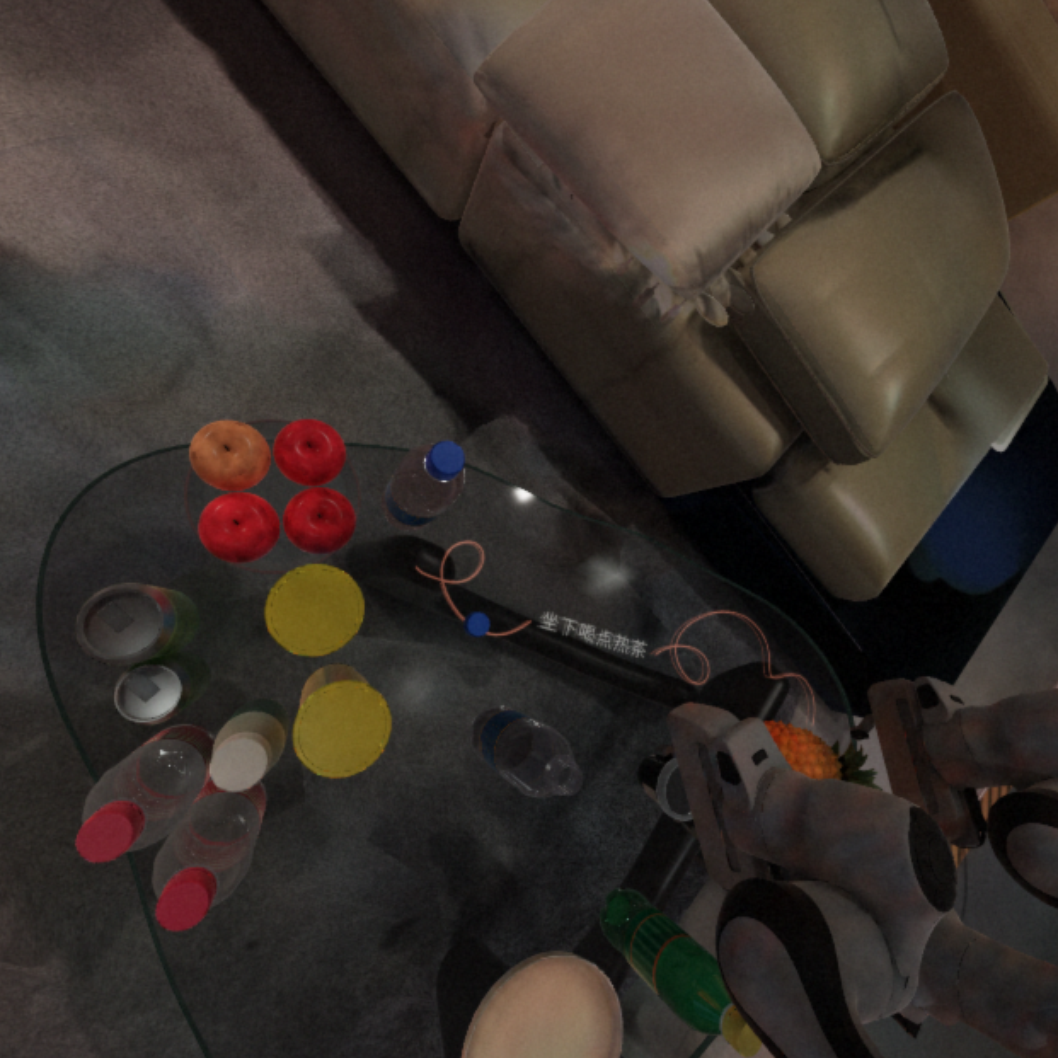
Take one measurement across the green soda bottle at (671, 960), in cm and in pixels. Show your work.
Real size ≈ 18.6 cm
Endpoints: (610, 892), (723, 1018)
Size in the image = √((723 - 610)² + (1018 - 892)²) = 169 px
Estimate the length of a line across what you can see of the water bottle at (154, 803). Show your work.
Real size ≈ 6.2 cm
Endpoints: (115, 765), (177, 826)
Size in the image = √((177 - 115)² + (826 - 765)²) = 87 px
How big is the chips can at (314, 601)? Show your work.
Real size ≈ 7.0 cm
Endpoints: (314, 564), (314, 655)
Size in the image = 655 - 564 = 91 px
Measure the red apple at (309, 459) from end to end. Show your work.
Real size ≈ 6.8 cm
Endpoints: (309, 419), (309, 485)
Size in the image = 485 - 419 = 66 px
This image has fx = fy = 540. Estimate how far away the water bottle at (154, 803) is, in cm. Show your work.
Distance = focal length × real size / size in the image = 540 × 6.2 / 87 = 38.5 cm
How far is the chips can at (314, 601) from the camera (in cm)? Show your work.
Distance = focal length × real size / size in the image = 540 × 7.0 / 91 = 41.5 cm
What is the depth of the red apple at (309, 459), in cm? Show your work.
Distance = focal length × real size / size in the image = 540 × 6.8 / 66 = 55.6 cm
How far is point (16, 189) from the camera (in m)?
0.859
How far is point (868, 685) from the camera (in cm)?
119.2
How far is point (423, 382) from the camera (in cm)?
107.3
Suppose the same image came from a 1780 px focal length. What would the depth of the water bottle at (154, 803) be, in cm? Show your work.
Distance = focal length × real size / size in the image = 1780 × 6.2 / 87 = 126.9 cm
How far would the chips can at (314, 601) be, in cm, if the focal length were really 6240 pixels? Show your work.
Distance = focal length × real size / size in the image = 6240 × 7.0 / 91 = 480.0 cm
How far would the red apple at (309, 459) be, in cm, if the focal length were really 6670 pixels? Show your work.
Distance = focal length × real size / size in the image = 6670 × 6.8 / 66 = 687.2 cm
